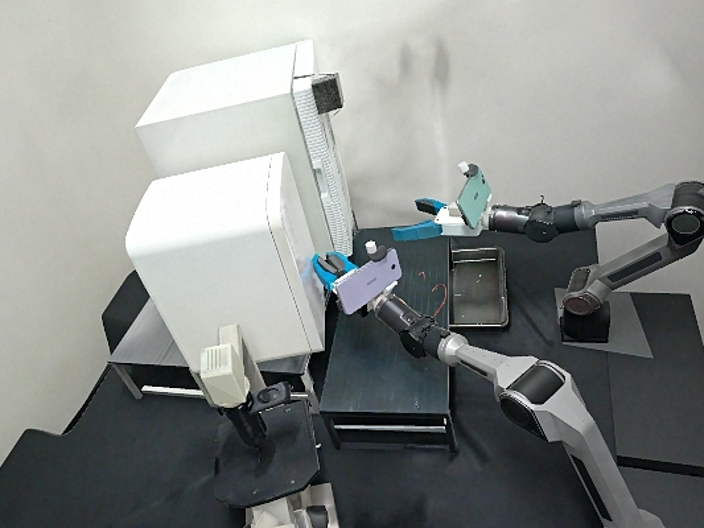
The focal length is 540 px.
Q1. Depth estimate for the white rounded appliance at x=238, y=217, please.
A1. Around 938 millimetres

Q2. Depth estimate for the spot at x=565, y=403, please.
A2. Around 791 millimetres

Q3. Depth estimate for the black desk riser at x=363, y=375, please.
A3. Around 1099 millimetres

Q4. Depth estimate for the beige microscope at x=275, y=460, please.
A4. Around 952 millimetres

Q5. Depth estimate for the dark grey block at x=330, y=98, please.
A5. Around 1102 millimetres

Q6. Depth estimate for the spot at x=200, y=139, please.
A6. Around 1132 millimetres

